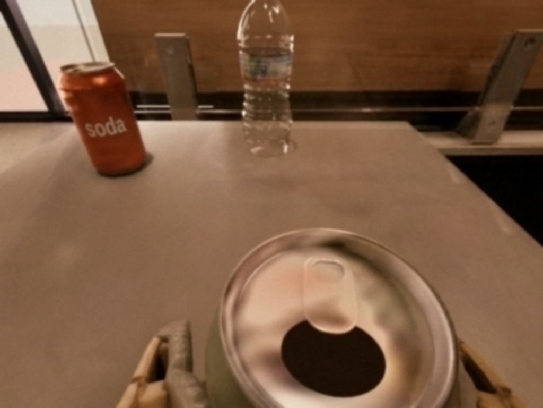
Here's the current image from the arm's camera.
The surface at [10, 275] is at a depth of 8.8 in.
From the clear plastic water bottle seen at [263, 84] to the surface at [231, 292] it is 11.9 in.
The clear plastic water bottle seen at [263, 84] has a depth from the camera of 12.8 in.
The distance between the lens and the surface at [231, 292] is 2.8 in.
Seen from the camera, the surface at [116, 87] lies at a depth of 11.9 in.
